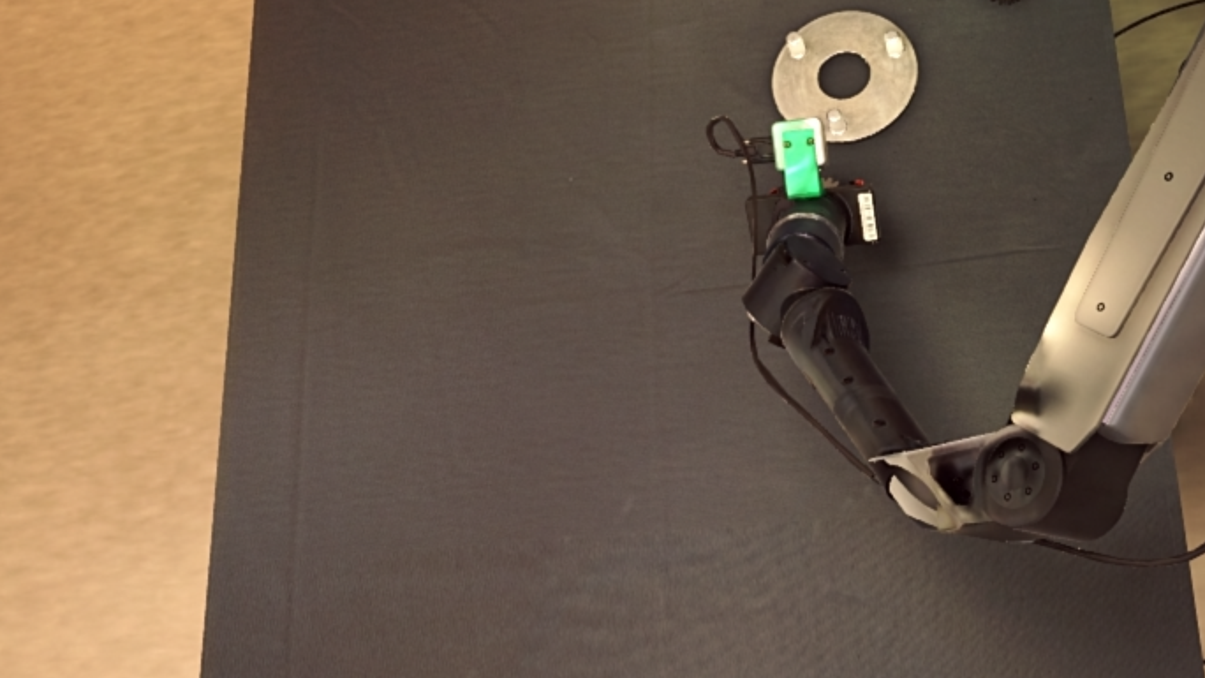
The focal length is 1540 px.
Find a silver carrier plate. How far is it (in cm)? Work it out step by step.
Pixel: (895, 81)
Endpoints: (771, 77), (917, 77)
Apparent span = 917 - 771 = 146 px
Real span: about 13.9 cm
Distance from the camera = focal length * real span / apparent span = 1540 * 13.9 / 146 = 146.6 cm
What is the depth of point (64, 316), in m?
2.74
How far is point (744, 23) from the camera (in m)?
1.51
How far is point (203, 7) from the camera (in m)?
2.89
